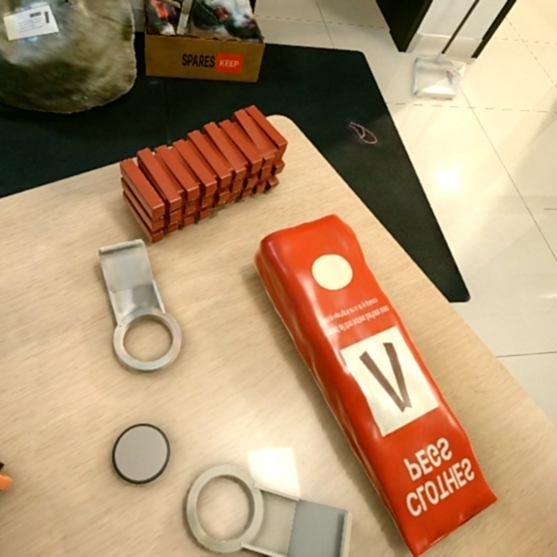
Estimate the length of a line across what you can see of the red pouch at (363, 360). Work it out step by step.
Physical span ≈ 31.2 cm
Edge pixels: (289, 227), (457, 527)
Apparent span = sqrt((457 - 289)^2 + (527 - 227)^2) = 344 px
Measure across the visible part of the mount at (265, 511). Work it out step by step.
Physical span ≈ 13.6 cm
Edge pixels: (185, 506), (351, 518)
Apparent span = sqrt((351 - 185)^2 + (518 - 506)^2) = 166 px
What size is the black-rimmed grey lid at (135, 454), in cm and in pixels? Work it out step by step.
Physical span ≈ 4.9 cm
Edge pixels: (112, 454), (170, 454)
Apparent span = 170 - 112 = 58 px
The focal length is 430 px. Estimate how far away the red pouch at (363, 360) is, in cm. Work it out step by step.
Depth = focal length * physical span / apparent span = 430 * 31.2 / 344 = 39.0 cm
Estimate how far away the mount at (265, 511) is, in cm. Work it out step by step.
Depth = focal length * physical span / apparent span = 430 * 13.6 / 166 = 35.2 cm
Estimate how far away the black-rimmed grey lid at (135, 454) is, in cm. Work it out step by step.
Depth = focal length * physical span / apparent span = 430 * 4.9 / 58 = 36.3 cm
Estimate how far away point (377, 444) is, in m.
0.373
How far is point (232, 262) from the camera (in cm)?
49.9
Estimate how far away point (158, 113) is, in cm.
168.2
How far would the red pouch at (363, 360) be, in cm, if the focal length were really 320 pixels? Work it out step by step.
Depth = focal length * physical span / apparent span = 320 * 31.2 / 344 = 29.0 cm
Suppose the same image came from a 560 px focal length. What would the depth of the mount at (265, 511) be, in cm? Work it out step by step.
Depth = focal length * physical span / apparent span = 560 * 13.6 / 166 = 45.9 cm
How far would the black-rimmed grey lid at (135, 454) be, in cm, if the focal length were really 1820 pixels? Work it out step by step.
Depth = focal length * physical span / apparent span = 1820 * 4.9 / 58 = 153.8 cm
